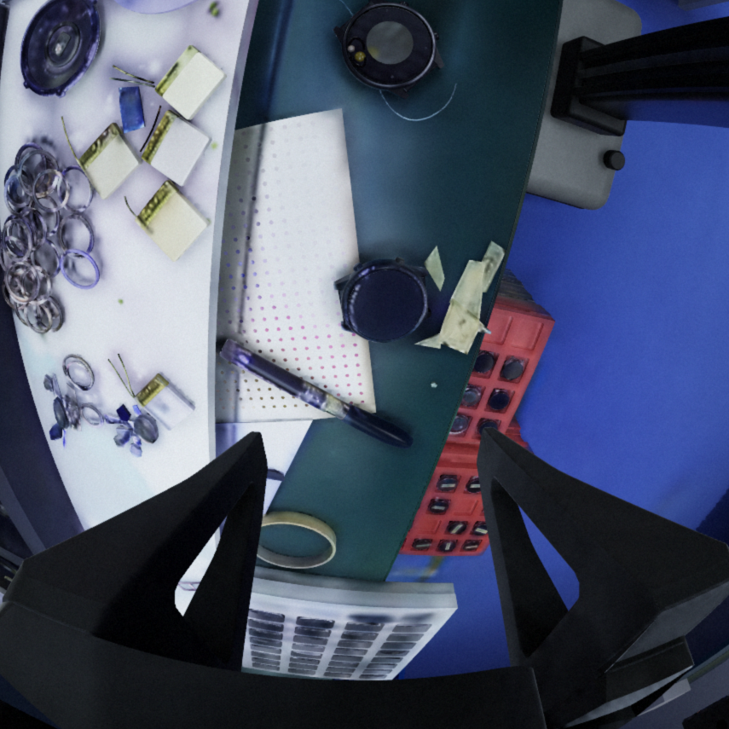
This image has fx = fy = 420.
To center the gripper's aim on the spot at pixel 183,41, which vertical direction in the camera picture?
up
How far ahead along the tool axis is the black pen at 348,410 from the TCP?
128 mm
Determine whether the black pen at 348,410 is positioned to the right of the gripper in the frame. Reply YES or NO.
NO
Forward distance along the gripper's axis, fingertips to the spot at pixel 183,41?
65 mm
In this wrist-cam shot, is the spot at pixel 183,41 right of the fingers? Reply YES or NO.
NO
